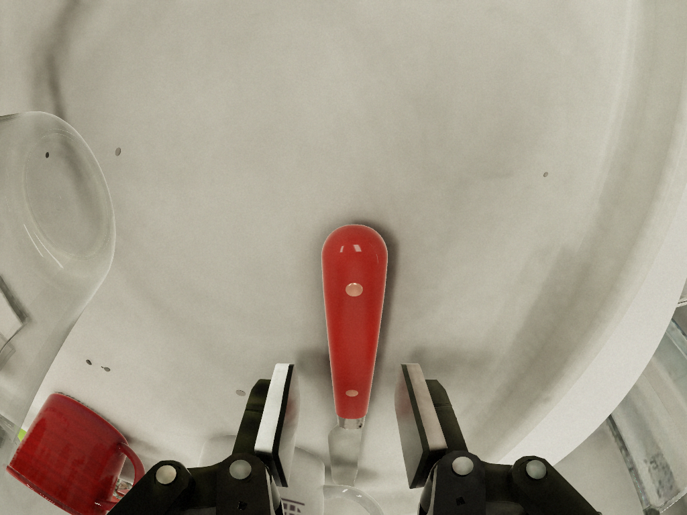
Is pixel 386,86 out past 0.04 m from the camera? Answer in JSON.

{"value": true}

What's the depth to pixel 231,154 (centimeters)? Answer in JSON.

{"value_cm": 7.4}

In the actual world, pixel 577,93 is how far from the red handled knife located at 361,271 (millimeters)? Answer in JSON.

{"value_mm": 81}

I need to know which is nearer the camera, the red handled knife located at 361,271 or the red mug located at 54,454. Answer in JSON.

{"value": "red handled knife"}

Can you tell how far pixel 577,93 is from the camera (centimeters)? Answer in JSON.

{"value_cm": 6.2}

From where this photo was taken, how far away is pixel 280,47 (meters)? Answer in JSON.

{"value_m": 0.060}

